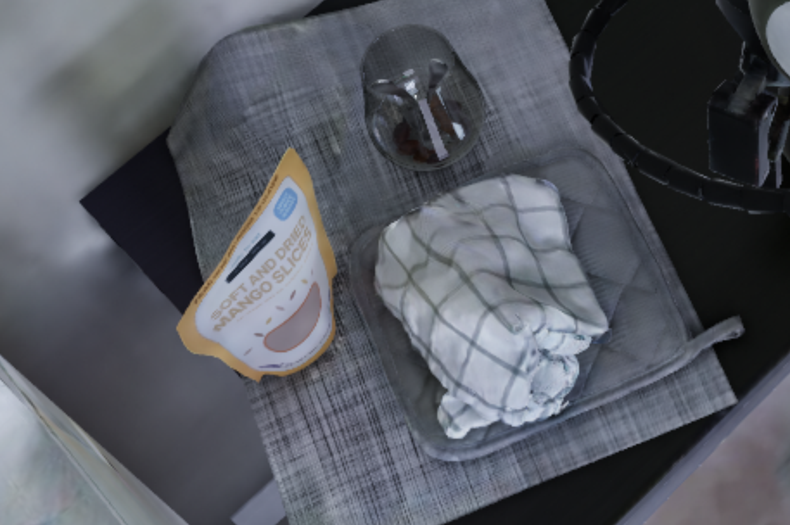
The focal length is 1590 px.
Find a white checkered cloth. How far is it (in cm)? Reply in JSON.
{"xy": [528, 287], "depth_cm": 112.9}
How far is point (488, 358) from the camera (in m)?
1.093
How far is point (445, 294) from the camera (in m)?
1.108
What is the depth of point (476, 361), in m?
1.102
